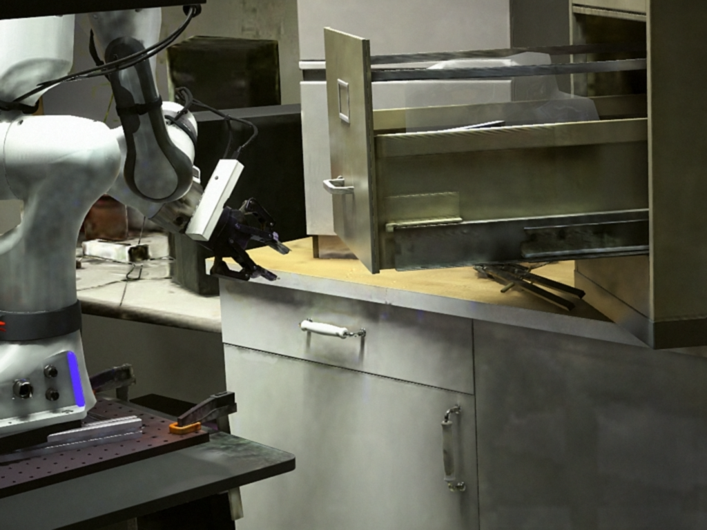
* **lens-to-spot at pixel column 594, row 3 distance:** 2.46 m
* **the spot at pixel column 26, row 338 depth estimate:** 2.23 m
* **measured depth of the spot at pixel column 546, row 310:** 2.57 m
* **Euclidean distance the spot at pixel column 546, row 310 to the small tripod located at column 504, row 272:** 0.20 m
* **the small tripod located at column 504, row 272 camera depth:** 2.76 m
* **depth at the spot at pixel column 517, row 20:** 2.86 m
* **camera range to the spot at pixel column 254, row 428:** 3.12 m
